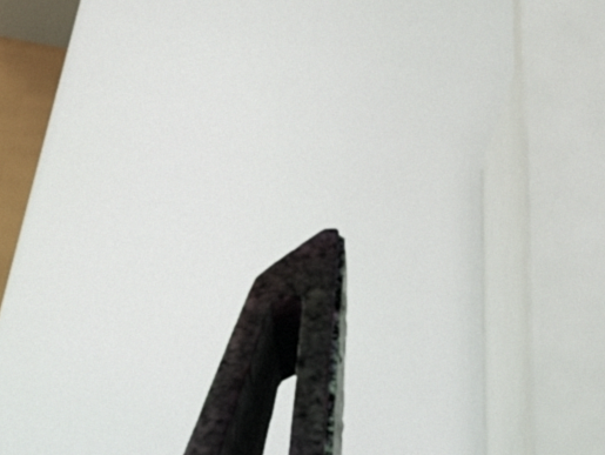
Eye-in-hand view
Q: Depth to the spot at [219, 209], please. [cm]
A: around 24 centimetres
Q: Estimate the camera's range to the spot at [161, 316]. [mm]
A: around 241 millimetres
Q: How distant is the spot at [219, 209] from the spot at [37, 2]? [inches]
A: around 30 inches
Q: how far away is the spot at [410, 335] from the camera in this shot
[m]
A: around 0.23 metres
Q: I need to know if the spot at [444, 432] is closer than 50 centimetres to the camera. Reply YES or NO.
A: YES
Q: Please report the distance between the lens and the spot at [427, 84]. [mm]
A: around 243 millimetres
